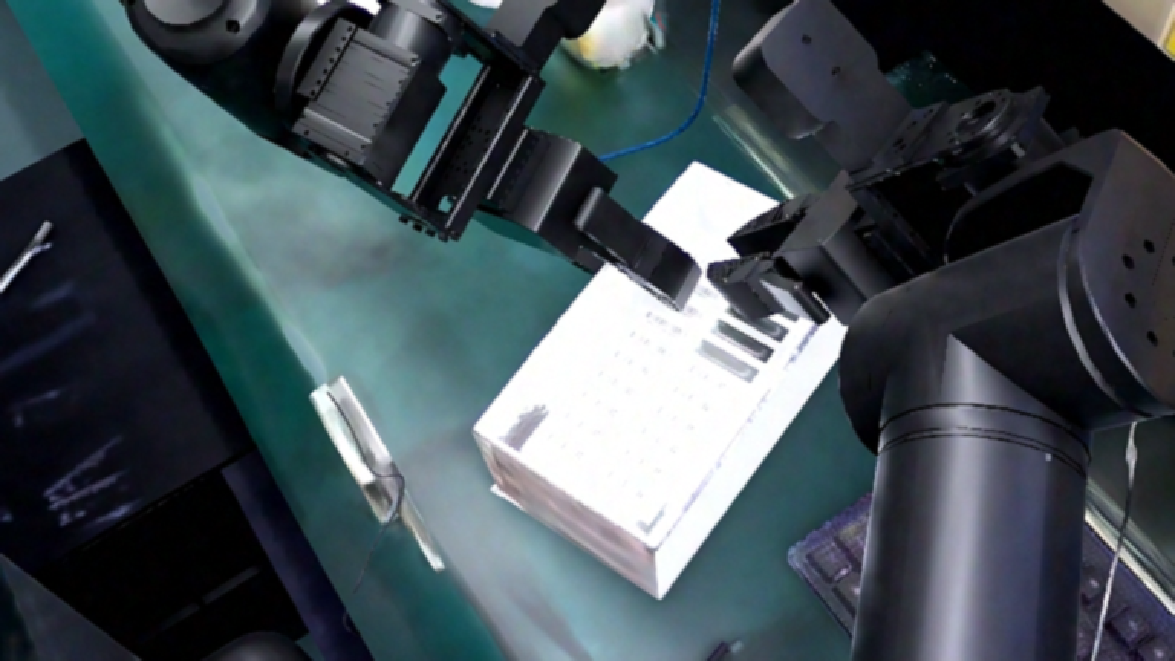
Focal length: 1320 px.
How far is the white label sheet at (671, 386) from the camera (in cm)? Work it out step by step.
Physical size ~ 8.6 cm
Endpoints: (612, 341), (723, 425)
Size in the image = sqrt((723 - 612)**2 + (425 - 341)**2) = 139 px
Depth = focal length * physical size / size in the image = 1320 * 8.6 / 139 = 81.7 cm
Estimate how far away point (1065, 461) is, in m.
0.460
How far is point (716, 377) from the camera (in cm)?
77.4
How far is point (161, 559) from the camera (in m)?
1.220
